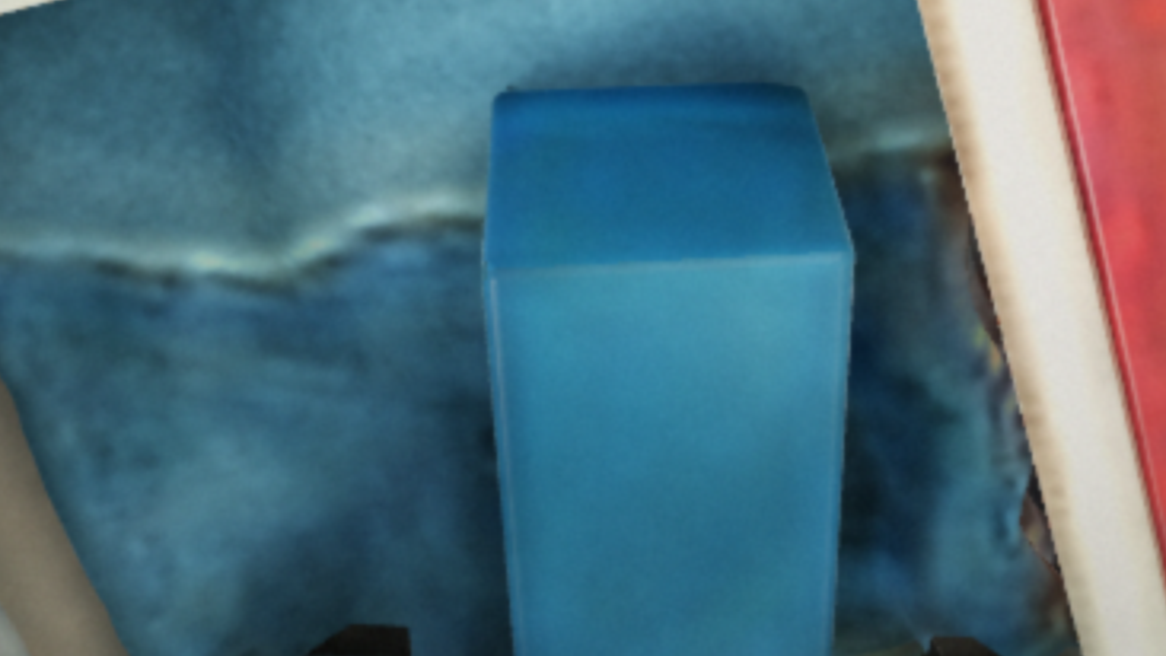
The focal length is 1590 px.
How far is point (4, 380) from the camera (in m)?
0.153
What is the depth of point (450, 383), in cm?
16.2
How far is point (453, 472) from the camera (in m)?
0.166
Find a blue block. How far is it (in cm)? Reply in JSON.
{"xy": [641, 616], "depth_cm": 13.8}
